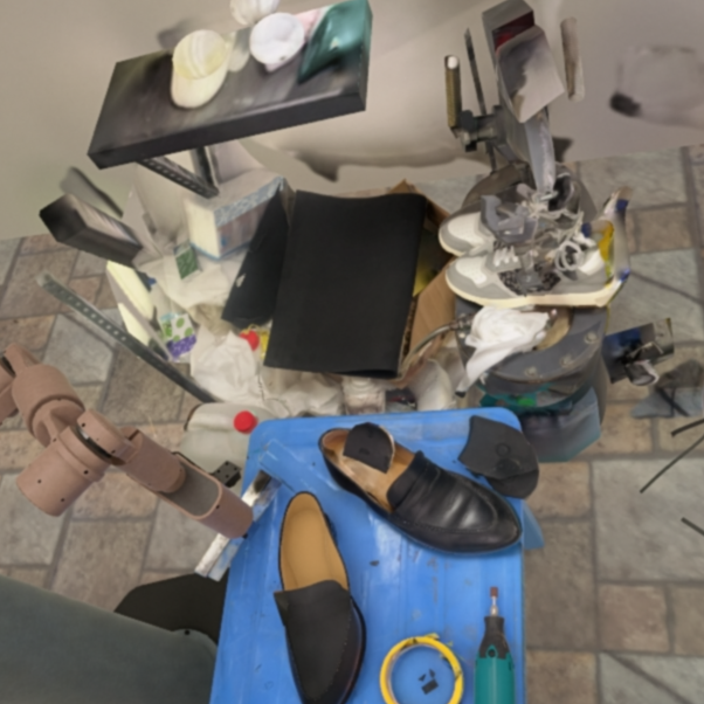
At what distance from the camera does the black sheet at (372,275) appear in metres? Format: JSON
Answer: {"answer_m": 1.44}
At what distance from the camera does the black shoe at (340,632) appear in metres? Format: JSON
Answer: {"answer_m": 0.94}
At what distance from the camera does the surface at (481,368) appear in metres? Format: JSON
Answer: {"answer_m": 1.19}
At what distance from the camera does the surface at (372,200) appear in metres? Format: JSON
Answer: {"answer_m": 1.50}
